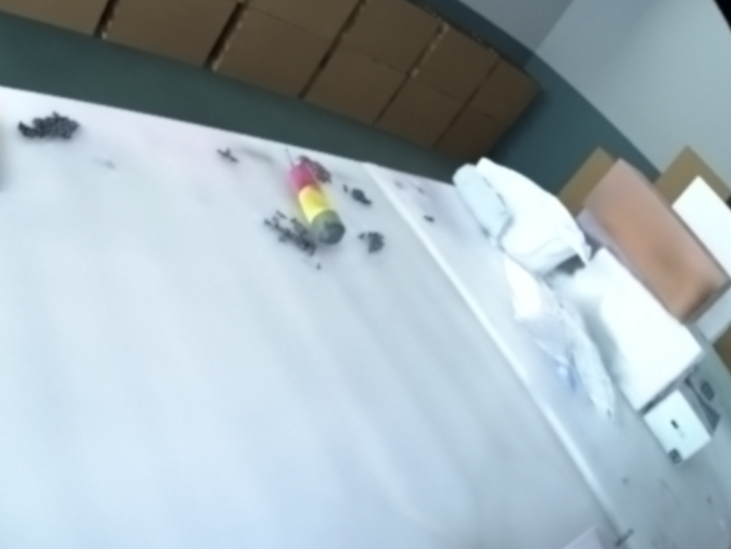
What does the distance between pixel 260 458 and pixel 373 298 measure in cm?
34.5

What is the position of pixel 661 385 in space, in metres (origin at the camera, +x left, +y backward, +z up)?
(-0.596, -1.119, -0.219)

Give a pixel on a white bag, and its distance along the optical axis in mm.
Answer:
(542, 238), 1209 mm

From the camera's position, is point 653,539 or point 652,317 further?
point 652,317

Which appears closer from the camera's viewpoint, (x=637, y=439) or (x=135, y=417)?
(x=135, y=417)

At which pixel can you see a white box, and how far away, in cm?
(677, 410), 111.2 cm

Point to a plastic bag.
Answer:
(548, 319)

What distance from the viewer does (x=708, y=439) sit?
1068 millimetres

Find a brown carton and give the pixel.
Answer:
(633, 200)

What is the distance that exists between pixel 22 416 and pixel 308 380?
301 millimetres

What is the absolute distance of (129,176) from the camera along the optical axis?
672 mm

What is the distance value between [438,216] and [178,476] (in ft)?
2.731

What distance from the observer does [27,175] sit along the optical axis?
0.561m

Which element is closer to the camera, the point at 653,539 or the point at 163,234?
the point at 163,234

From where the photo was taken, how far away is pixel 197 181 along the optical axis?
2.475ft

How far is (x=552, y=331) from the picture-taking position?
109.4 centimetres

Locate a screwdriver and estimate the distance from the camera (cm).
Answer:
(320, 209), 82.9 cm

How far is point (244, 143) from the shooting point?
0.909m

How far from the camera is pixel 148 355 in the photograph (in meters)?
0.511

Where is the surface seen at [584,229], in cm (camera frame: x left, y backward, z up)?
(-46.9, -124.8, 8.7)

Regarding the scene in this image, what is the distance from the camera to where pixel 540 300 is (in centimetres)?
113.8

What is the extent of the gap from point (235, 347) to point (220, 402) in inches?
2.98
